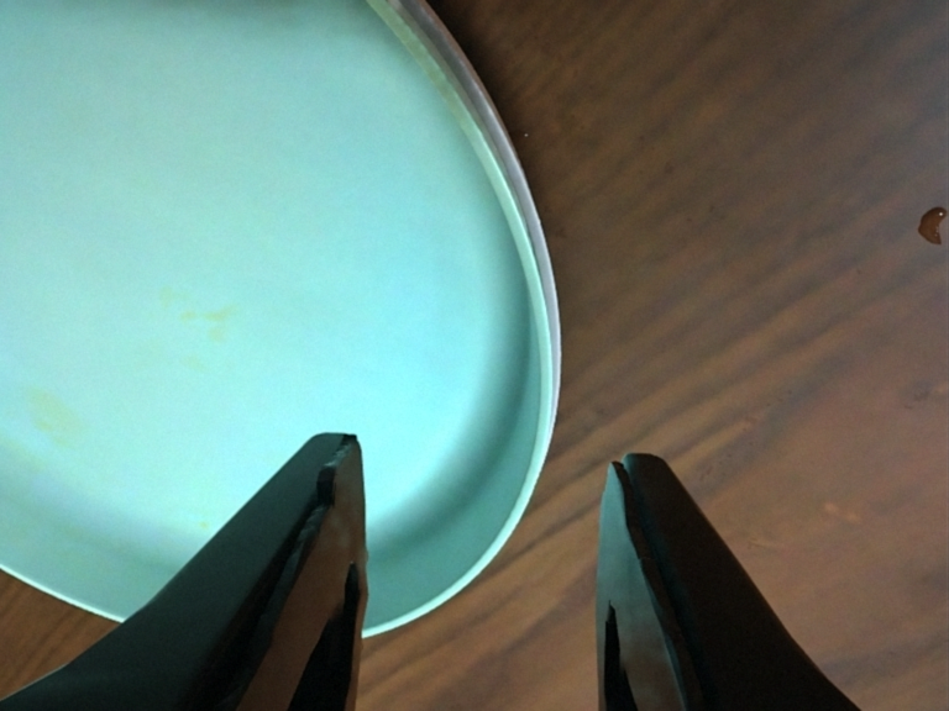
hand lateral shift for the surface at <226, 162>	left by 0.053m
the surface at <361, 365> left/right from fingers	left by 0.030m
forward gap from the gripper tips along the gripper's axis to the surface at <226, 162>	0.107m
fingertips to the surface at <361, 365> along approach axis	0.101m
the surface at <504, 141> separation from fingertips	0.085m
